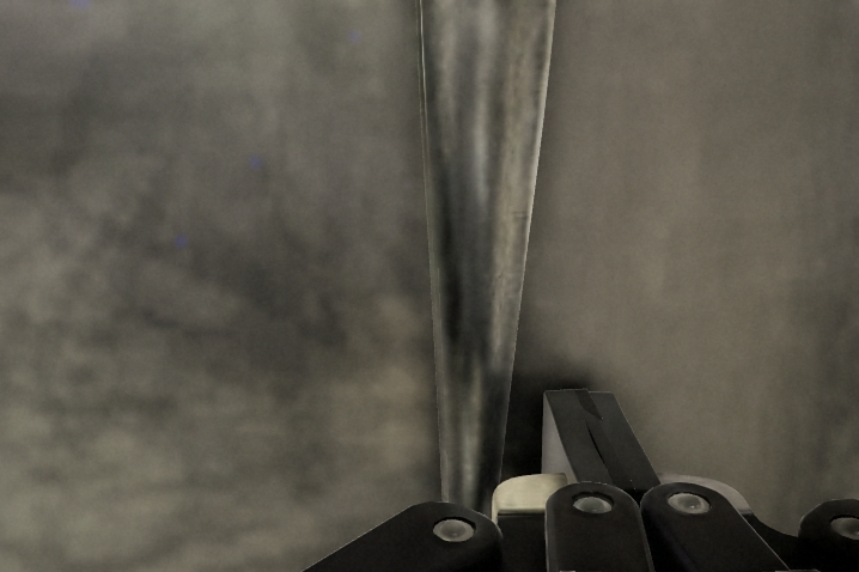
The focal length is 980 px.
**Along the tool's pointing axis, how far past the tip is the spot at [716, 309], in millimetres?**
10

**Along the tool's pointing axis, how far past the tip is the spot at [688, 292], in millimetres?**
8

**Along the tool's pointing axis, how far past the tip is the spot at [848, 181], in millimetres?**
16

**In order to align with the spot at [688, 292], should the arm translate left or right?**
right

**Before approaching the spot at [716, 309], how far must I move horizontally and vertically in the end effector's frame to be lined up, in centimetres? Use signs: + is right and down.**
2.6, -2.1

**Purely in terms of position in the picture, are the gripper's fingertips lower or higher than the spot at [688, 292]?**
Lower.

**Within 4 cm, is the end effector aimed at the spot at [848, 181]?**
No.

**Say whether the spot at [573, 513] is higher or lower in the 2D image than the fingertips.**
Lower.

